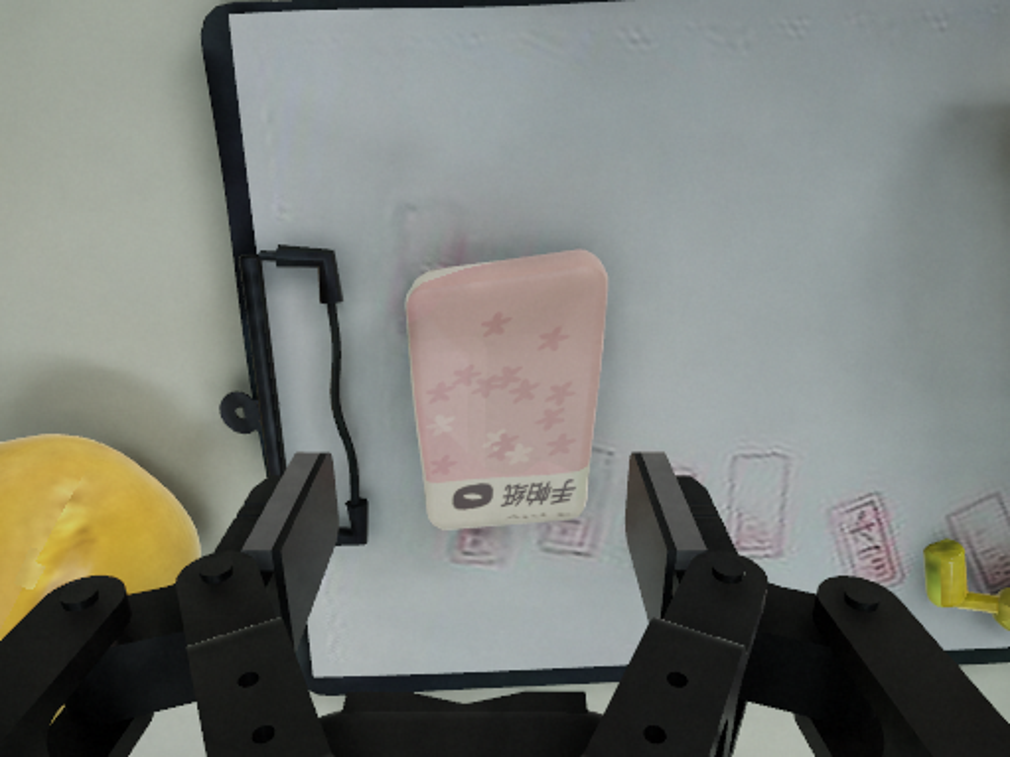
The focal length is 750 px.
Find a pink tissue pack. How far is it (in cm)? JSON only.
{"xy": [547, 320], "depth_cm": 19.5}
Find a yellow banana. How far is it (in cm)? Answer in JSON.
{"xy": [943, 554], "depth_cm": 24.3}
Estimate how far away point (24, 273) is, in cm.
22.4
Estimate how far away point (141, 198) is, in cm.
21.7
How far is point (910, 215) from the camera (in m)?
0.214
